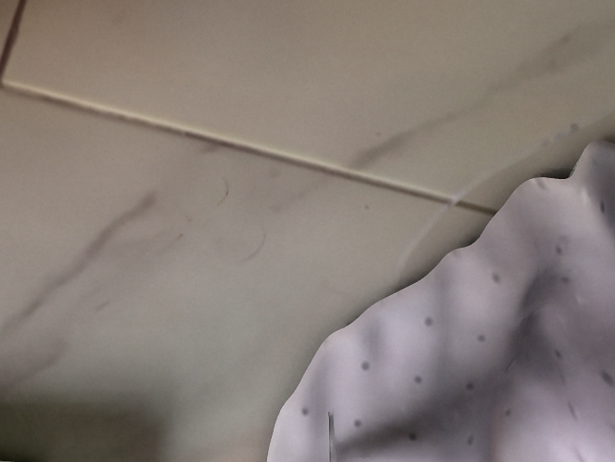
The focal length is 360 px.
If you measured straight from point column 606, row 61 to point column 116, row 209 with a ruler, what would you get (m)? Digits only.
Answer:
0.227
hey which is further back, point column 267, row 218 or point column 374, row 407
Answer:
point column 267, row 218
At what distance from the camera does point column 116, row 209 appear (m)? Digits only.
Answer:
0.160
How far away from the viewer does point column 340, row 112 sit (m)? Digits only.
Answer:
0.160
